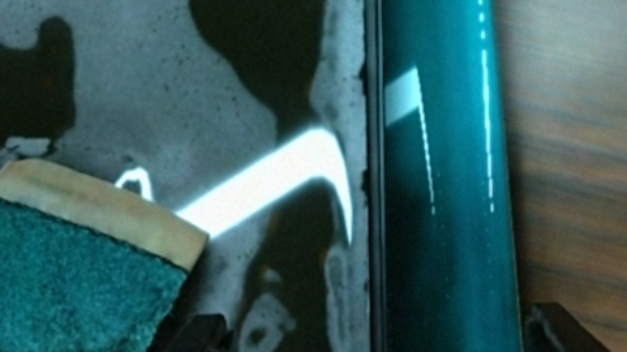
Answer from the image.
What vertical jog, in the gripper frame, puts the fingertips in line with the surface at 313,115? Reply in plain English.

The TCP, moving up or down in the gripper's frame to center on the surface at 313,115, needs to go 27 mm down.

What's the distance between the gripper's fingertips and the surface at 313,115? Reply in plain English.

110 mm.

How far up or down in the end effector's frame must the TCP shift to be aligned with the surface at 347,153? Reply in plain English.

The gripper's vertical error to the surface at 347,153, expressed in its own frame, is 34 mm down.

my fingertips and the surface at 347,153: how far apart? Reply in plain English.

The fingertips are 105 mm from the surface at 347,153.

